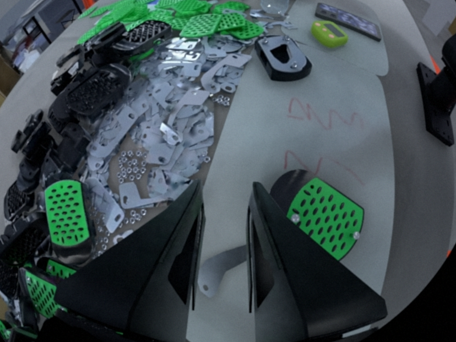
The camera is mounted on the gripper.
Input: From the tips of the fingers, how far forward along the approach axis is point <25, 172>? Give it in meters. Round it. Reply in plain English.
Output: Ignoring sideways offset, point <25, 172> is ahead of the fingertips along the gripper's axis by 0.07m.
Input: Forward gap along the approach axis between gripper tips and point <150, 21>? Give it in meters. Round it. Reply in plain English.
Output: To be level with point <150, 21>, the gripper must still advance 0.31m.
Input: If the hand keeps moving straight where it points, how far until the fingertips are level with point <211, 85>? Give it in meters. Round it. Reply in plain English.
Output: Moving straight along its axis, the tool tip reaches the level of point <211, 85> after 0.19m.
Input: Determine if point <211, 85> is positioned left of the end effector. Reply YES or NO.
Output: YES
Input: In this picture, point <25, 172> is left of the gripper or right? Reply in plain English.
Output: For alignment with point <25, 172>, the direction of travel is left.
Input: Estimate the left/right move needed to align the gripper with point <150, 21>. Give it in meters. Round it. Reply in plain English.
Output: With respect to the gripper tips, the lateral displacement of point <150, 21> is 0.15m left.
